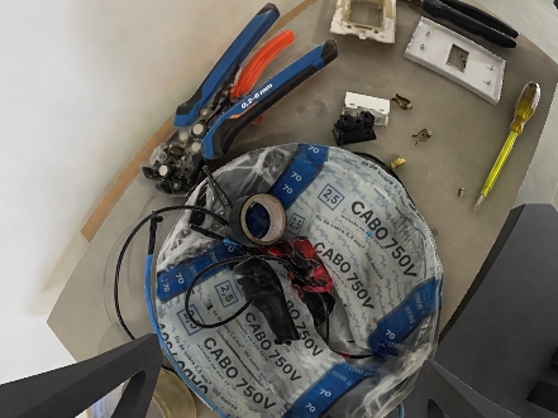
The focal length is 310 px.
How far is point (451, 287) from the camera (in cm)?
25.9
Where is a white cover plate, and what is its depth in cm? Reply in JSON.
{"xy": [489, 67], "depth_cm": 28.9}
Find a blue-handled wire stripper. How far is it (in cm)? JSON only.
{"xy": [211, 126], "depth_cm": 25.7}
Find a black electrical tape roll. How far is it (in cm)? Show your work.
Position in the image: (276, 231)
Edge pixels: (229, 219), (287, 219)
Size in pixels = 287 - 229 = 58 px
Physical size ≈ 4.4 cm
Distance = focal length × physical size / size in pixels = 310 × 4.4 / 58 = 23.5 cm
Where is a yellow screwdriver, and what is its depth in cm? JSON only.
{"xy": [520, 119], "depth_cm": 26.4}
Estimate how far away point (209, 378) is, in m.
0.222
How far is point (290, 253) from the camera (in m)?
0.242
